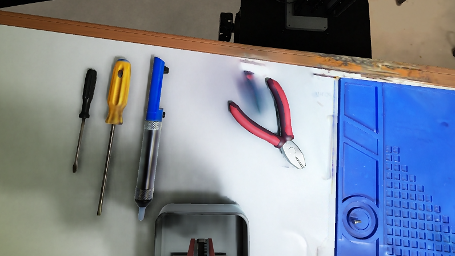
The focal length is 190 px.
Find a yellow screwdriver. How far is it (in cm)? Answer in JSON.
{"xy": [114, 106], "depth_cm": 20.9}
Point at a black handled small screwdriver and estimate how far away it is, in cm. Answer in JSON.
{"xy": [87, 86], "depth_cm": 22.0}
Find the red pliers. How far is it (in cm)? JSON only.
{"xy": [279, 140], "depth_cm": 21.0}
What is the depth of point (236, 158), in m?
0.220
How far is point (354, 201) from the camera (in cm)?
21.0
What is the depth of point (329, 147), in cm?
22.2
